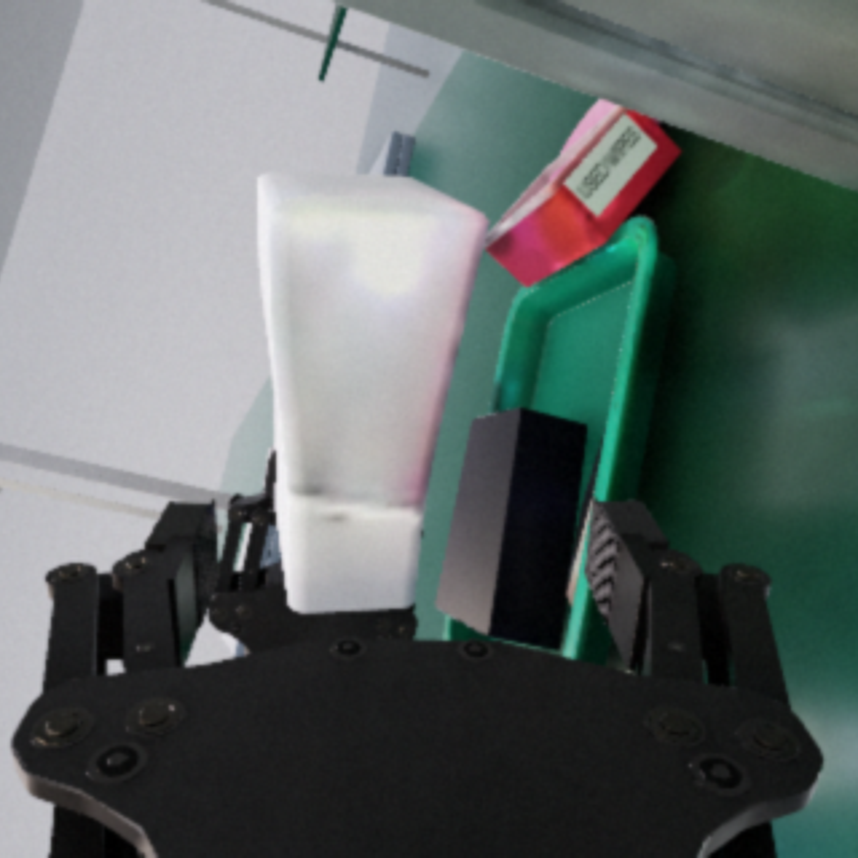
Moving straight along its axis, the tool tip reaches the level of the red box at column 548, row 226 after 37.0 cm.
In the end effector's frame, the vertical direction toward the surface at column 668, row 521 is down.
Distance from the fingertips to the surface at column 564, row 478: 36.6 cm.
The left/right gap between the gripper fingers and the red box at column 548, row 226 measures 9.5 cm to the right.
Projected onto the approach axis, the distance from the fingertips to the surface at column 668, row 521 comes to 22.9 cm.
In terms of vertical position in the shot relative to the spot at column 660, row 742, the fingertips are further up.
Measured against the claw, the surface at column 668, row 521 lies right.
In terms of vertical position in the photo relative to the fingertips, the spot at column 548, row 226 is further up.
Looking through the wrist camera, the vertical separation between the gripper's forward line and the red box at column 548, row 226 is 0.8 cm up.
